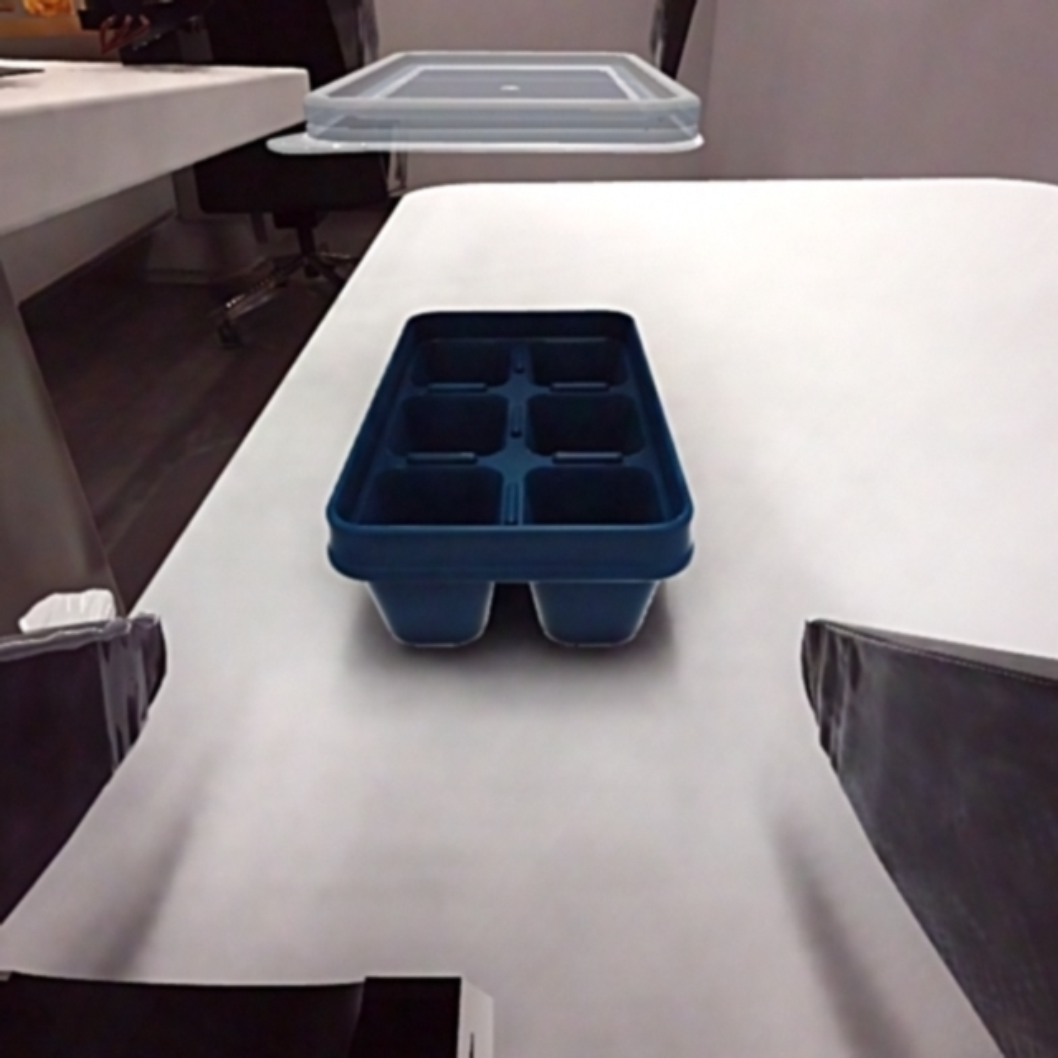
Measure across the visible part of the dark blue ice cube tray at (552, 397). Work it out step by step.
Physical size ~ 6.3 cm
Opposite edges: (337, 479), (683, 475)
Size in pixels = sqrt((683 - 337)**2 + (479 - 475)**2) = 346 px
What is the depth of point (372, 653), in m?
0.147
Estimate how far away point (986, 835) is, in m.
0.065
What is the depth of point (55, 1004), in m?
0.015
